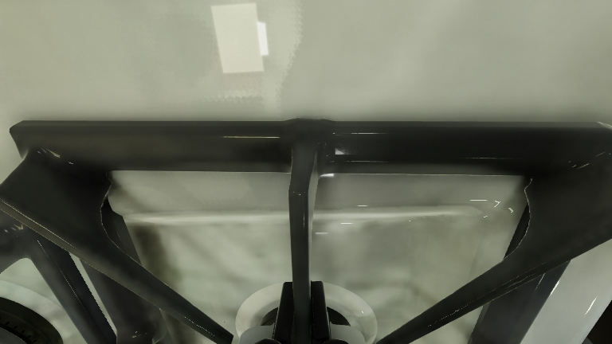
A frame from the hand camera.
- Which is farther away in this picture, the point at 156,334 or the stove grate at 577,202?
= point at 156,334
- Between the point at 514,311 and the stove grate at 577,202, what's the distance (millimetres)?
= 73
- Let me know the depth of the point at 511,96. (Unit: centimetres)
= 9
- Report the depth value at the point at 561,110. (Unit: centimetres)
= 9
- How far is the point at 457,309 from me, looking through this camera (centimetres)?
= 9
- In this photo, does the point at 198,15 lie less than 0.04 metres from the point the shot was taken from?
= no
